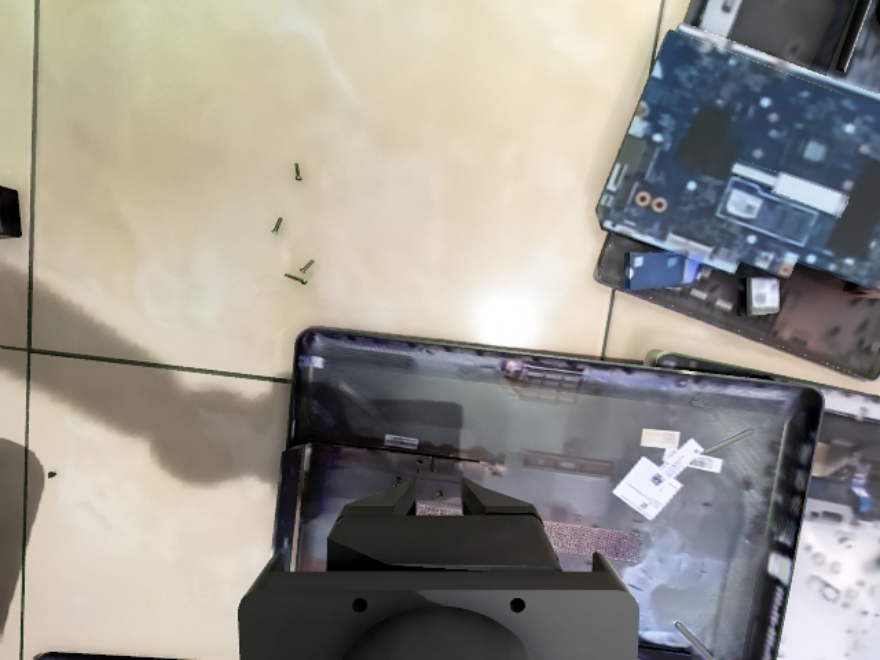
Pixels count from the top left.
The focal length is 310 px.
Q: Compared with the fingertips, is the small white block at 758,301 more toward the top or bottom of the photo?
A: The small white block at 758,301 is closer to the top edge than the fingertips.
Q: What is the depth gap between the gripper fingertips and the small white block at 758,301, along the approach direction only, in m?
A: 0.037 m in the pointing direction.
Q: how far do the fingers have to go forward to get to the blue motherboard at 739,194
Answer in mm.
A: Around 31 mm forward.
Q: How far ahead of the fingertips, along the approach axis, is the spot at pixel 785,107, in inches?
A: Something like 1.1 in.
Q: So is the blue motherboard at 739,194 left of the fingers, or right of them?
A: Right, no doubt.
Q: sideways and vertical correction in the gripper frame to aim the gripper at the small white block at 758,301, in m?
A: Go 0.216 m right and 0.109 m up.
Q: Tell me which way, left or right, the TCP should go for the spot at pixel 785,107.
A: Pretty sure it's right.
